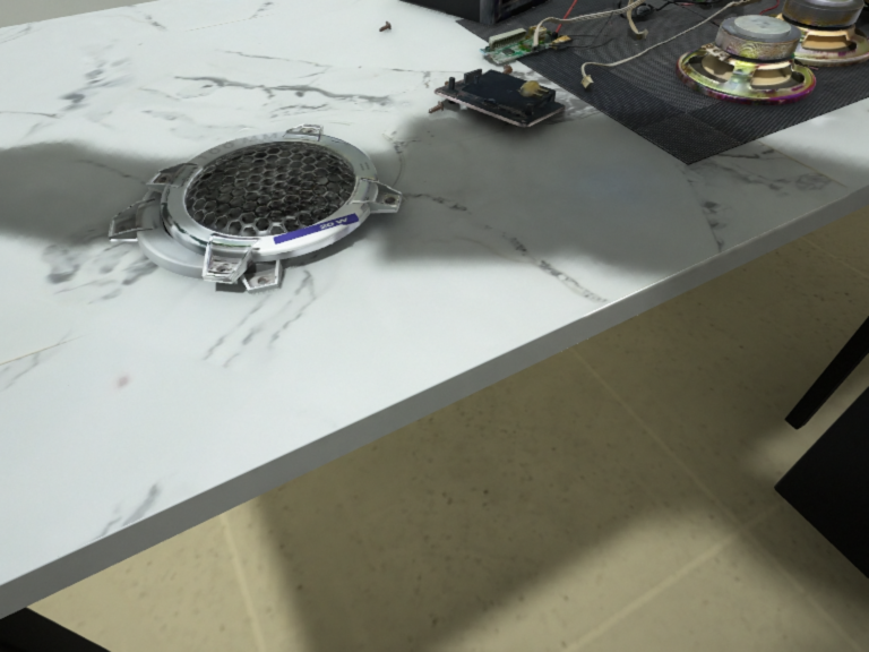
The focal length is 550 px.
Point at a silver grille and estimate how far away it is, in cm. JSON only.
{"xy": [148, 236], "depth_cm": 26.9}
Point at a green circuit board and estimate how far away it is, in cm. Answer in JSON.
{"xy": [518, 43], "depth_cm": 42.7}
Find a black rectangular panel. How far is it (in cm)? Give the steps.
Pixel: (517, 95)
Edge pixels: (449, 77), (555, 113)
Span in the image = √((555 − 449)² + (113 − 77)²) = 112 px
Real span ≈ 7.4 cm
Distance = focal length × real span ÷ span in the image = 550 × 7.4 ÷ 112 = 36.3 cm
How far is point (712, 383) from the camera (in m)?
1.177
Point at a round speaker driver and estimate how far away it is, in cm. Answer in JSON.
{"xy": [733, 65], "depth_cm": 36.4}
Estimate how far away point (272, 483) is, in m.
0.201
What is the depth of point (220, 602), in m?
0.898
